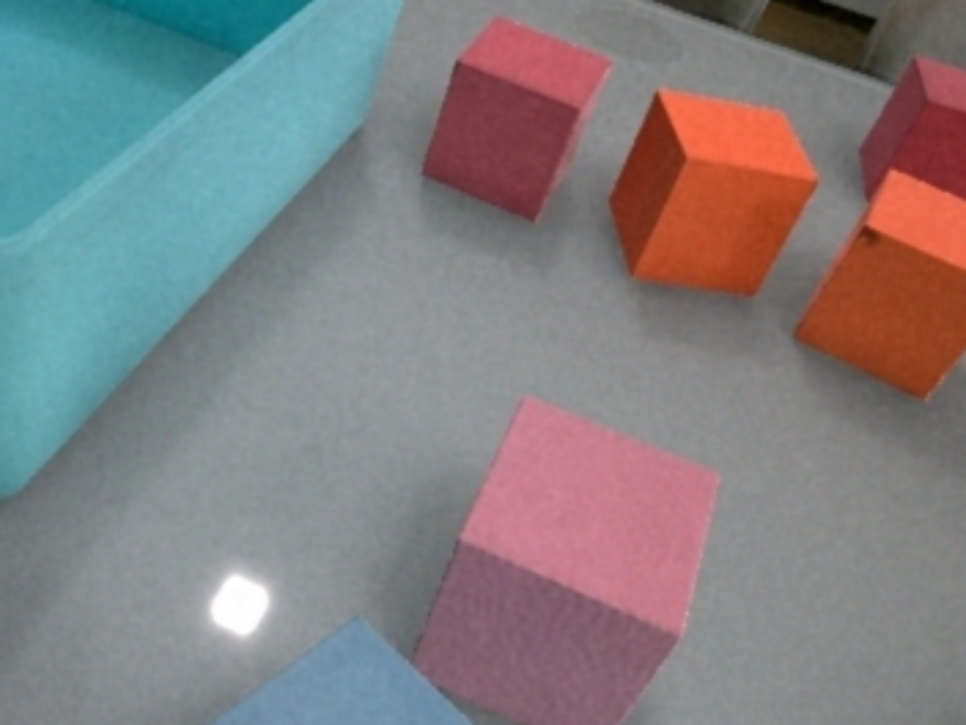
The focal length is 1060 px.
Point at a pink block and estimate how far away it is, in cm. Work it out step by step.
Position in the image: (539, 531)
Opposite edges: (513, 720), (633, 439)
Size in pixels = sqrt((633 - 513)^2 + (720 - 439)^2) = 306 px
True size ≈ 8.5 cm
Depth = focal length * true size / size in pixels = 1060 * 8.5 / 306 = 29.4 cm
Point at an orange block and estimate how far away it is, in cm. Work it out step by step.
Position in the image: (882, 325)
Opposite edges: (872, 376), (960, 200)
Size in pixels = sqrt((960 - 872)^2 + (376 - 200)^2) = 197 px
True size ≈ 8.1 cm
Depth = focal length * true size / size in pixels = 1060 * 8.1 / 197 = 43.6 cm
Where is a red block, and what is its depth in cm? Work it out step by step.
Position in the image: (525, 124)
Opposite edges: (478, 197), (545, 34)
Size in pixels = sqrt((545 - 478)^2 + (197 - 34)^2) = 176 px
True size ≈ 8.0 cm
Depth = focal length * true size / size in pixels = 1060 * 8.0 / 176 = 48.2 cm
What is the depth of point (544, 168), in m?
0.469
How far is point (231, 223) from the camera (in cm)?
39.5
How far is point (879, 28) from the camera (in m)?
0.730
